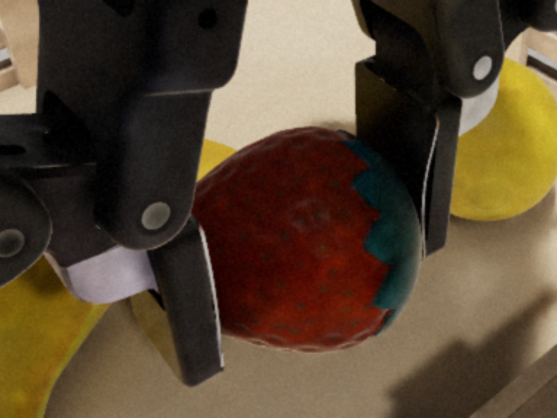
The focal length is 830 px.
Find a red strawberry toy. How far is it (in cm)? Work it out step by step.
Position in the image: (303, 227)
Edge pixels: (283, 130), (338, 351)
Span in the image = √((338 - 283)² + (351 - 130)²) = 228 px
Physical span ≈ 4.0 cm
Depth = focal length × physical span / span in the image = 830 × 4.0 / 228 = 14.6 cm
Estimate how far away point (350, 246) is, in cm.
13.5
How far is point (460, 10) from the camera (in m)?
0.12
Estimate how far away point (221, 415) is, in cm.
23.5
